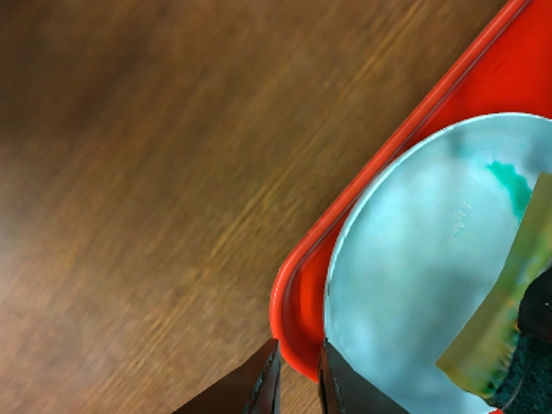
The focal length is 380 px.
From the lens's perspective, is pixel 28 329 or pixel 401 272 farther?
pixel 401 272

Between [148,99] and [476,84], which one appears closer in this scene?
[148,99]

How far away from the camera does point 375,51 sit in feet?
0.576

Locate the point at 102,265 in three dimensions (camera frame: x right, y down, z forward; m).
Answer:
(-0.078, 0.026, 0.177)

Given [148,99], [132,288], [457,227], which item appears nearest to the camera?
[148,99]

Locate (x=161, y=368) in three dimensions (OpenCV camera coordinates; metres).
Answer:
(-0.058, 0.083, 0.198)

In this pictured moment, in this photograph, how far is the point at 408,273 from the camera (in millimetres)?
207

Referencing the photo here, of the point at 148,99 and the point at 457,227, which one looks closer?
the point at 148,99

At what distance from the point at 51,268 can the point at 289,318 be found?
0.369ft

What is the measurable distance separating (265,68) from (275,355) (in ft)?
0.394

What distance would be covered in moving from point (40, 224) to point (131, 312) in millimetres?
56

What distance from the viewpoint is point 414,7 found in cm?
17.4

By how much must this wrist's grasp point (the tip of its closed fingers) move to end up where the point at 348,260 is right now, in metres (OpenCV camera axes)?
(0.028, -0.034, 0.036)

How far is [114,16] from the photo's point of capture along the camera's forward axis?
0.152 meters

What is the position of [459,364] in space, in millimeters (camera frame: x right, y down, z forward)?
(76, 65, 150)

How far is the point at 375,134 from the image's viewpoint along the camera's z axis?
0.614 ft

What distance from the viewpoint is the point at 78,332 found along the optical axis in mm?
183

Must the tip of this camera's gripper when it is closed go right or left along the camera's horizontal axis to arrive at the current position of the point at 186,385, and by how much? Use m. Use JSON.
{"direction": "left", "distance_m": 0.058}

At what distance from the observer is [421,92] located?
18.6 centimetres

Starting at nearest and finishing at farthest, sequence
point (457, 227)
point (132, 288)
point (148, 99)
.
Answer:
1. point (148, 99)
2. point (132, 288)
3. point (457, 227)

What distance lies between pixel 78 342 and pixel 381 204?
0.530 ft

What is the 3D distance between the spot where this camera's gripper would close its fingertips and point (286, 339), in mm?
29

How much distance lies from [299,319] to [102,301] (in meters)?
0.098

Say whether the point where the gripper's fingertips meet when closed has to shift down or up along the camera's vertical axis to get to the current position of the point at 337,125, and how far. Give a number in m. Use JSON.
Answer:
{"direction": "up", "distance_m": 0.102}

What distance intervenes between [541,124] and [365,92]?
0.300ft

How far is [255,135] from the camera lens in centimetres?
17.5

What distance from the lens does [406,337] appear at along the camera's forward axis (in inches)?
8.61
